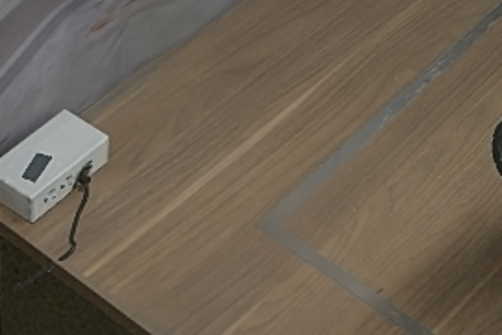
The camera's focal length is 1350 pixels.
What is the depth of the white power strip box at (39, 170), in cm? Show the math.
Actual size ≈ 14.6 cm
Edge pixels: (0, 203), (93, 127)
Size in pixels = √((93 - 0)² + (203 - 127)²) = 120 px
Distance from the camera = focal length · actual size / size in pixels = 1350 · 14.6 / 120 = 164.2 cm
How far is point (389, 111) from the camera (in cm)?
177.4
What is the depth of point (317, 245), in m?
1.62
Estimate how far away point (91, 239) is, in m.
1.58
